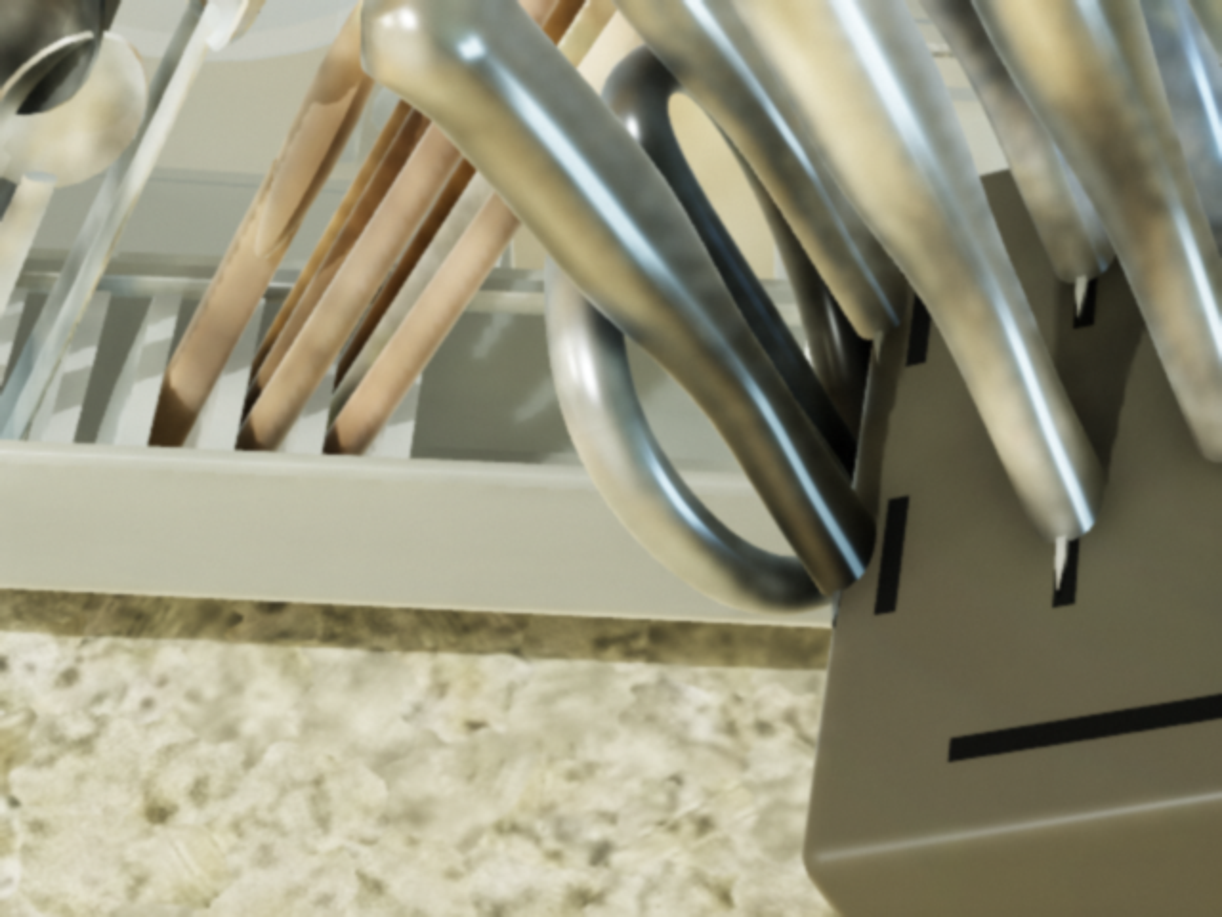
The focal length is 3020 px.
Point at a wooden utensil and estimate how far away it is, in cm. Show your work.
Position in the image: (266, 245)
Edge pixels: (243, 217), (292, 242)
Size in pixels = √((292 - 243)² + (242 - 217)²) = 55 px
Physical size ≈ 1.0 cm
Distance = focal length × physical size / size in pixels = 3020 × 1.0 / 55 = 54.9 cm
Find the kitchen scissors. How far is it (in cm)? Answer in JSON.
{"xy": [646, 497], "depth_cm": 40.2}
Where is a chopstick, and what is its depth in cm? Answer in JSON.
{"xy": [373, 388], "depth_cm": 54.5}
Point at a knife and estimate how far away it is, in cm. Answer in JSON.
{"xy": [663, 285], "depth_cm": 39.1}
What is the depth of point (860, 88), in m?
0.364
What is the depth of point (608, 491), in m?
0.403
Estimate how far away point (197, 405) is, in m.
0.568
